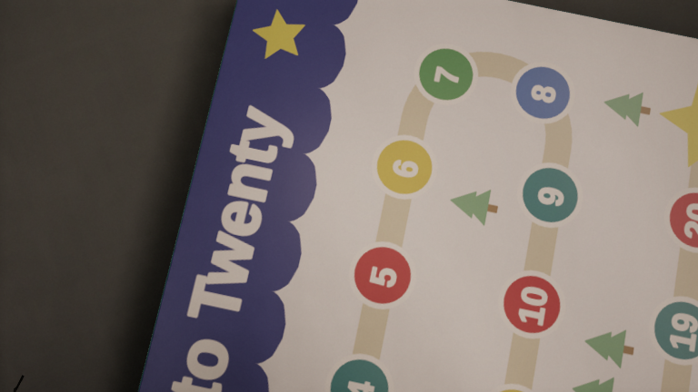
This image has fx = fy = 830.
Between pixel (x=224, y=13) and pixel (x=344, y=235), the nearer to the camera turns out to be pixel (x=344, y=235).
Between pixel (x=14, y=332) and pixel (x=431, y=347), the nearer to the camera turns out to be pixel (x=431, y=347).
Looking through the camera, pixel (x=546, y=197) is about 8.4in away.
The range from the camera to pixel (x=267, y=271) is 8.2in.
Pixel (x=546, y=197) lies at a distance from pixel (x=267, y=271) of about 2.9in.
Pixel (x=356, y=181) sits 8.4in from the camera.
